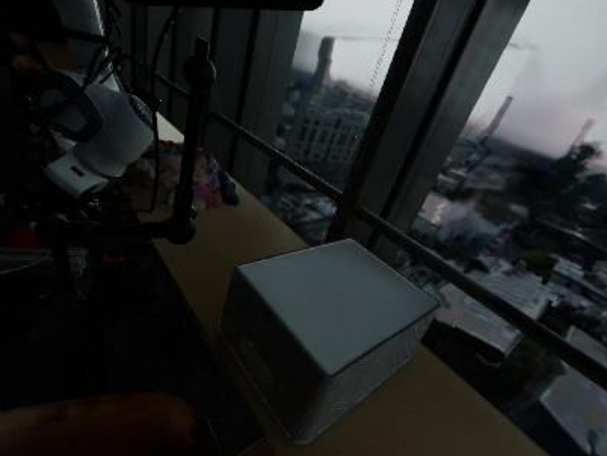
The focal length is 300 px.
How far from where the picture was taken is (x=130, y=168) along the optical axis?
1.146 metres

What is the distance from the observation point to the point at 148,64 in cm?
209.3

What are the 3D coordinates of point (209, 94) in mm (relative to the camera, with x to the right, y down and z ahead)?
(-463, -649, 1485)

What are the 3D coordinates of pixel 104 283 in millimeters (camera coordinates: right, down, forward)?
(-420, 118, 628)

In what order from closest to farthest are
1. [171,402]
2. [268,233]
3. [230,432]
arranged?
[171,402]
[268,233]
[230,432]

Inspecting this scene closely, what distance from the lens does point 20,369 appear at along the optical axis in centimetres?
112.0

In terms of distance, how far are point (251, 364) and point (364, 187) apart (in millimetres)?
580

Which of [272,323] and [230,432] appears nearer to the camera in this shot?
[272,323]

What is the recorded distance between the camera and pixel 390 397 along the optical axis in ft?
1.986

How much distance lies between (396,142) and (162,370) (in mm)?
1279

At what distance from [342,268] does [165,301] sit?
127.6 centimetres

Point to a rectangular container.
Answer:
(322, 358)

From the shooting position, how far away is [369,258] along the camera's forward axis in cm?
73.5

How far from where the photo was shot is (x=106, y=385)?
39.59 inches

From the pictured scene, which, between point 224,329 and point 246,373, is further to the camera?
point 224,329

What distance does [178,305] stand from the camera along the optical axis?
5.232 feet

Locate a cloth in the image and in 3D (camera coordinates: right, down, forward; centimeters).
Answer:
(225, 192), at (-28.7, -12.8, 111.3)

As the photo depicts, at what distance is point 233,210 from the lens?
1086mm

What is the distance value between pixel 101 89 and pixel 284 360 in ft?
1.760
